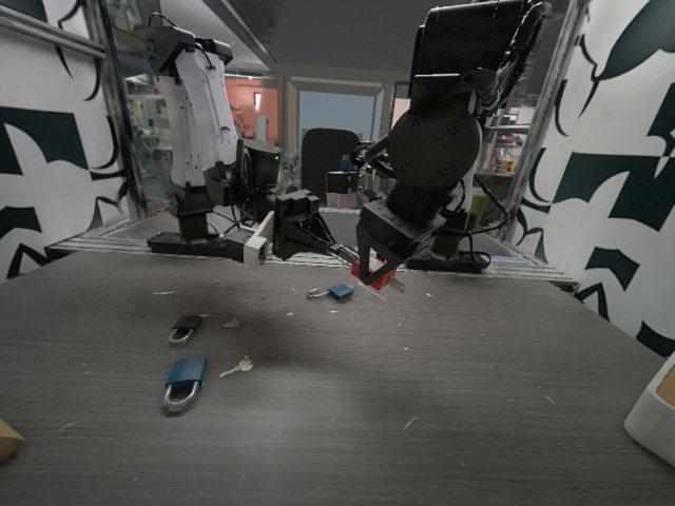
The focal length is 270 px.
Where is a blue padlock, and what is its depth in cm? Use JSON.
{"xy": [185, 374], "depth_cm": 31.1}
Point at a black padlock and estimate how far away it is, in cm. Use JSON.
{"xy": [187, 327], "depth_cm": 39.0}
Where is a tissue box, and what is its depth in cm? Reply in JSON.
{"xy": [648, 428], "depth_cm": 27.7}
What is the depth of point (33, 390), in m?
0.297
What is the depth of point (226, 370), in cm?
33.9
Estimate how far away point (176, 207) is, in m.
0.577
